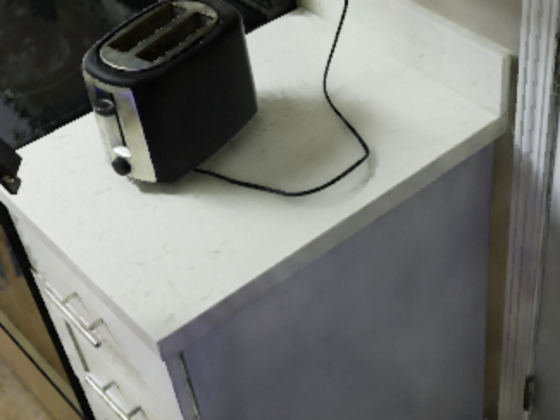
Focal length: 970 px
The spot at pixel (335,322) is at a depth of 5.0 feet.
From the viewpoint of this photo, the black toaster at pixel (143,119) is 4.4 feet away.
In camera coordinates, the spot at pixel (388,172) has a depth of 4.6 feet.
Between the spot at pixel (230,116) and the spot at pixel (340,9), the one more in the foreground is the spot at pixel (230,116).
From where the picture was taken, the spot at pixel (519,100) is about 4.7 feet away.
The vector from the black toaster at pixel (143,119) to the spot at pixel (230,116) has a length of 0.5 feet.
